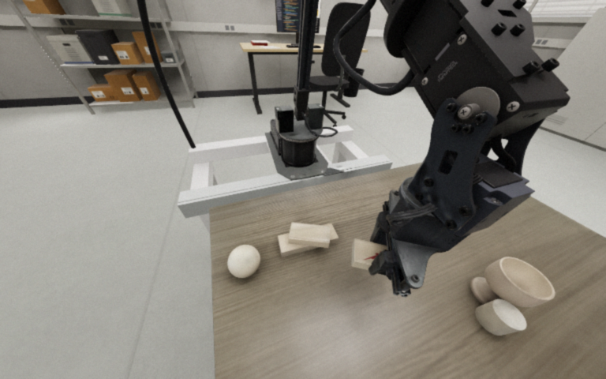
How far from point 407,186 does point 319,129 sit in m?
0.313

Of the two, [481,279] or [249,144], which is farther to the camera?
[249,144]

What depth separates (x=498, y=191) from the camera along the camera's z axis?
88mm

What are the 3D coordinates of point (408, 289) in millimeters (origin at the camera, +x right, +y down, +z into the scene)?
(83, 78, 141)

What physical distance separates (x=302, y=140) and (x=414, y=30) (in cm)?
28.0

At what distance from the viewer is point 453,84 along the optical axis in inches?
3.61

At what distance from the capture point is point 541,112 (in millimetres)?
79

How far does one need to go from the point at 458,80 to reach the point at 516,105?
0.028 m

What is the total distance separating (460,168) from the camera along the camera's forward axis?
9.2 centimetres

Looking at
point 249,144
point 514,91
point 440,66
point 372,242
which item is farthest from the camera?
point 249,144

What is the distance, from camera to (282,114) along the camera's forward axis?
36.8cm

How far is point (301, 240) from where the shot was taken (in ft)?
0.853

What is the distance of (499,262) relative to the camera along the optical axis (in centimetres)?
21.2

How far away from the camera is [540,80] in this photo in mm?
78

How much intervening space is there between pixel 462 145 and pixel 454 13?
66mm

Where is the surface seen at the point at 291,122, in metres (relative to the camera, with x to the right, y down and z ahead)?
(-0.025, -0.143, 0.388)

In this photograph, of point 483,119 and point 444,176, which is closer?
point 483,119
